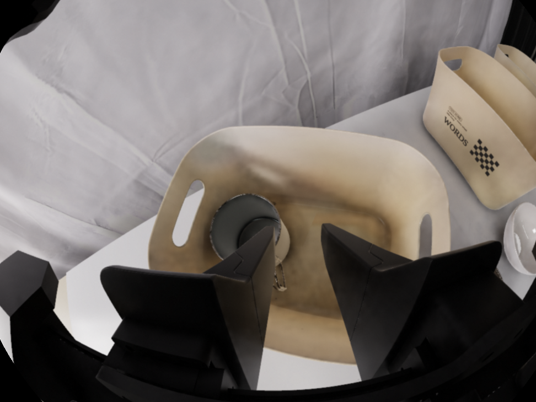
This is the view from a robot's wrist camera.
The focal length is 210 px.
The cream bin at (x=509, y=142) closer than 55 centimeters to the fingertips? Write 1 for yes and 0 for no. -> 1
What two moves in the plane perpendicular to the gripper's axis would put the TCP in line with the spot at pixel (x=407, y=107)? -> 24.6 centimeters to the right; 10.9 centimeters up
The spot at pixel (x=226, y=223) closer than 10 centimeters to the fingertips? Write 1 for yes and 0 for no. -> 0
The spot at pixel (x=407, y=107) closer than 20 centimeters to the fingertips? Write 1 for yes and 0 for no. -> 0
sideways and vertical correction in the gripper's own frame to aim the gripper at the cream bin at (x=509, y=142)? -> 26.7 centimeters to the right; 6.8 centimeters up
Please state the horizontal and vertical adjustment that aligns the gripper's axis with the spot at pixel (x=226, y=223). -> 7.7 centimeters to the left; 6.7 centimeters down
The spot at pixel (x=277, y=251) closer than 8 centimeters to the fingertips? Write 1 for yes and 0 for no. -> 0
